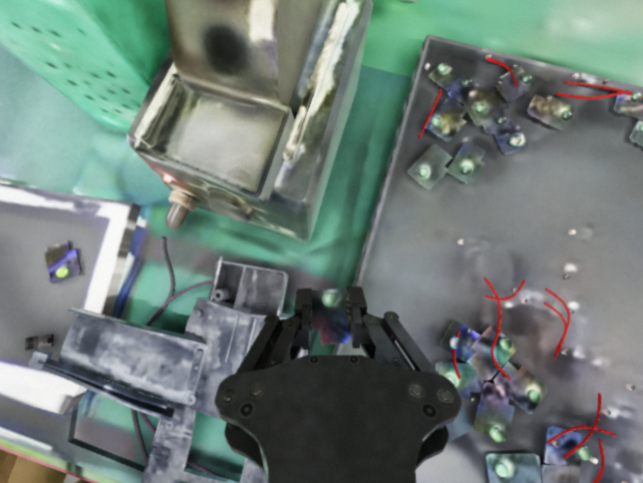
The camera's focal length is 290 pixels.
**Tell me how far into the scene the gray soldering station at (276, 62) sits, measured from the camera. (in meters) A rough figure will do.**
0.13 meters

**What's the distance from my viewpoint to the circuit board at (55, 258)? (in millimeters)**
224 millimeters

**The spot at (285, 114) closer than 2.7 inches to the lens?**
No

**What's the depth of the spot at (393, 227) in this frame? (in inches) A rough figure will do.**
9 inches

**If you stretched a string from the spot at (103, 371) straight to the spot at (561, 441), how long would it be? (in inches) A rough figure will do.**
13 inches

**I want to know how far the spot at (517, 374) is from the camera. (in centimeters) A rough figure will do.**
22 centimeters

